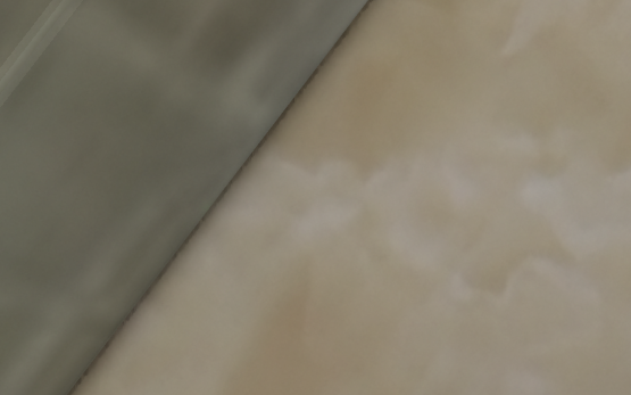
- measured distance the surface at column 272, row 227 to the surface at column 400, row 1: 0.066 m
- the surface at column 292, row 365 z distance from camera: 0.230 m
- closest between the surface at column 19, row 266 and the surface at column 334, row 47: the surface at column 19, row 266
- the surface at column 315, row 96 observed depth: 0.248 m
